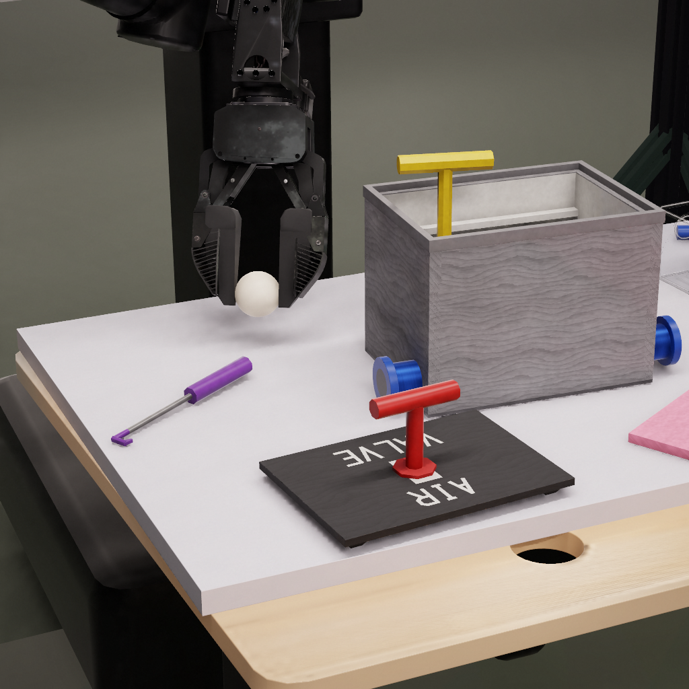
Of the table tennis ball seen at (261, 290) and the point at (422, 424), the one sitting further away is the table tennis ball seen at (261, 290).
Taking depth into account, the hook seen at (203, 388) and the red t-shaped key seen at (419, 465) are 0.23m apart.
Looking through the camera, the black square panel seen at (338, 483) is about 1.24m away.
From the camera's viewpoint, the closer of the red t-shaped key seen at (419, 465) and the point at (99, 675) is the red t-shaped key seen at (419, 465).
